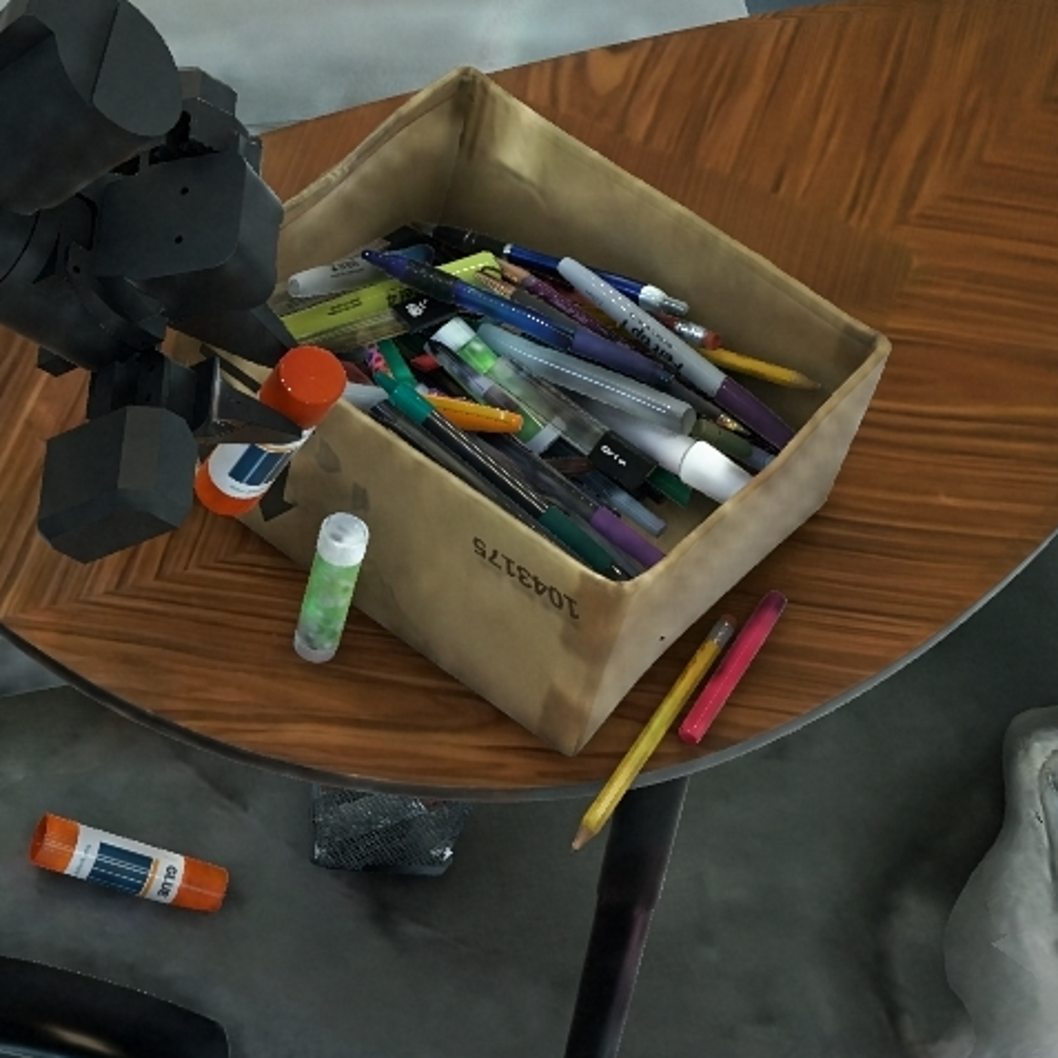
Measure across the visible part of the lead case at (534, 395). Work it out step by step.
Physical span ≈ 5.5 cm
Endpoints: (493, 364), (596, 441)
Apparent span = √((596 - 493)² + (441 - 364)²) = 129 px
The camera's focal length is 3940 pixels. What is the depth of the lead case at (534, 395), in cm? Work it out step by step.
Distance from the camera = focal length · physical span / apparent span = 3940 · 5.5 / 129 = 168.0 cm
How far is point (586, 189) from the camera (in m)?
1.71
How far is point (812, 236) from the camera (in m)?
1.84
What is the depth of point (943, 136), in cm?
189.7
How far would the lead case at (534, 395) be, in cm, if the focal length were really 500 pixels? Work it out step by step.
Distance from the camera = focal length · physical span / apparent span = 500 · 5.5 / 129 = 21.3 cm
